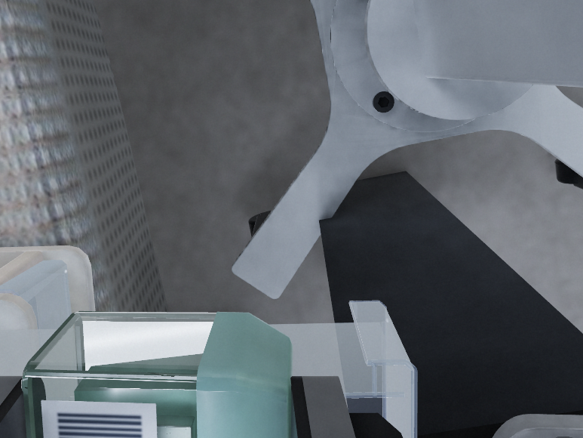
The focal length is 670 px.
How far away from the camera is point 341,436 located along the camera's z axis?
7.8cm

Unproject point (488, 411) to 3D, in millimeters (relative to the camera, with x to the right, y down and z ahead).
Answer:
(96, 94, 336)

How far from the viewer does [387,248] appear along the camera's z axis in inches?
25.11

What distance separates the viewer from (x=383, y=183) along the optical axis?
3.136ft

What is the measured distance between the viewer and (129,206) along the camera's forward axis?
1.264 feet

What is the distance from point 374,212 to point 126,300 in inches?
18.93

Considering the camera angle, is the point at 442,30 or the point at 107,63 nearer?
the point at 107,63

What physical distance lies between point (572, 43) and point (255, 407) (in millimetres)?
248

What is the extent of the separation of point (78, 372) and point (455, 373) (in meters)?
0.323

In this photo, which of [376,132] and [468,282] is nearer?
[468,282]

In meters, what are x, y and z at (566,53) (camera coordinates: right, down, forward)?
(0.116, -0.070, 0.289)

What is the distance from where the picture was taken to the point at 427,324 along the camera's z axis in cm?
45.1

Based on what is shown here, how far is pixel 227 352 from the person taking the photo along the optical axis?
0.091 metres

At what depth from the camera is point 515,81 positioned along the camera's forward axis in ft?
1.199

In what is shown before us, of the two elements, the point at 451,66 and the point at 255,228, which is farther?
the point at 255,228

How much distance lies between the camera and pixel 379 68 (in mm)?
614

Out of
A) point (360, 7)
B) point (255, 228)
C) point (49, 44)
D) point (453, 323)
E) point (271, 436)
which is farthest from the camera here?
point (255, 228)

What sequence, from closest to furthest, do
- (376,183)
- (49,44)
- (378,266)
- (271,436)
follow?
(271,436) → (49,44) → (378,266) → (376,183)

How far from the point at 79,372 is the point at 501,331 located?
1.218ft

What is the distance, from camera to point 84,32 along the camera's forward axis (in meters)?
0.359

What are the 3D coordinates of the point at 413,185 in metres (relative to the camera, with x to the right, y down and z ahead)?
(0.162, -0.045, 0.900)

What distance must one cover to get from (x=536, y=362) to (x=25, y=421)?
33.6 cm

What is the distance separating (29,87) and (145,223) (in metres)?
0.154
